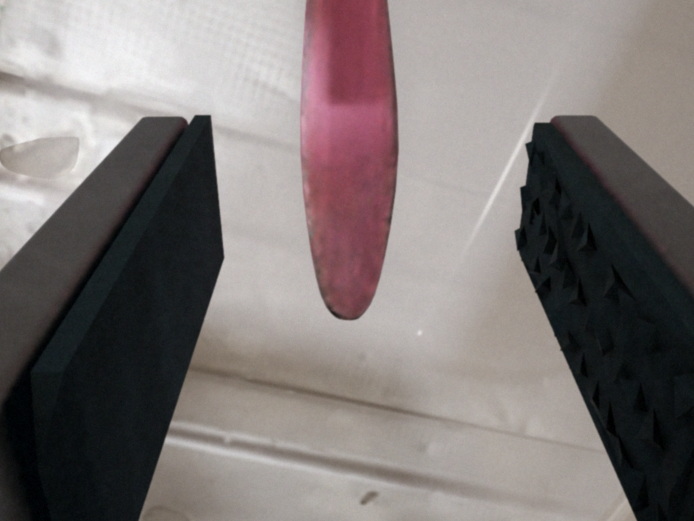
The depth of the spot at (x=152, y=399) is 6.3 centimetres.
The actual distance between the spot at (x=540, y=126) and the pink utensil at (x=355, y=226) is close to 7.1 centimetres.
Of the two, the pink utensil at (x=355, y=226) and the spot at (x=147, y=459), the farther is the pink utensil at (x=355, y=226).
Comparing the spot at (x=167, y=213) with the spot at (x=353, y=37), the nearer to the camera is the spot at (x=167, y=213).
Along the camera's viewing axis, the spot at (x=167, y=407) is 6.8 centimetres out.
